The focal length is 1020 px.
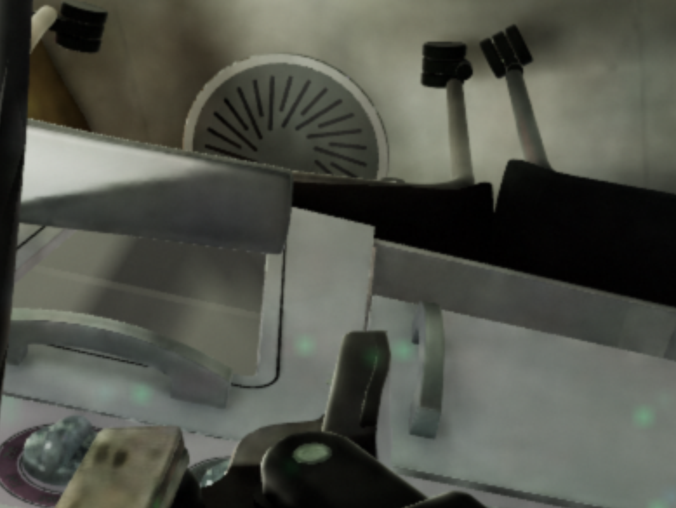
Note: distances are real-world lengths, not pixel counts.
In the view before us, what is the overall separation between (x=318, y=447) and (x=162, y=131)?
1.189 meters

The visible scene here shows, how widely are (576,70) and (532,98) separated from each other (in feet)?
0.198

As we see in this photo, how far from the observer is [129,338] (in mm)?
490

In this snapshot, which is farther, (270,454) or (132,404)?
(132,404)

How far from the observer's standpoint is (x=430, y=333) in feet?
1.816

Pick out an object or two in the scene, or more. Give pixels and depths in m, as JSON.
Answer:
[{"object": "cabinet door", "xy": [628, 444], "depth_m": 0.545}]

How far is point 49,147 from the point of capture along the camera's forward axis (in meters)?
0.593

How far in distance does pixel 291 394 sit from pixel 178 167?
0.150 m

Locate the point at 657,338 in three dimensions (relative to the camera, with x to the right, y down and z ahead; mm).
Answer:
(246, 65, 761)

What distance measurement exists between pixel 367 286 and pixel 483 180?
2.068ft

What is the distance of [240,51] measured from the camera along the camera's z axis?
4.024ft

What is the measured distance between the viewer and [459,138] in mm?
940

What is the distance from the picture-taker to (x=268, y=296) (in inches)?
24.25

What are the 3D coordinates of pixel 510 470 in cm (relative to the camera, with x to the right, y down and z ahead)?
(8.6, 10.8, 49.9)

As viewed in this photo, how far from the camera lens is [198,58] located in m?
1.236

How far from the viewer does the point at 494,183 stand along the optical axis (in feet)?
4.122
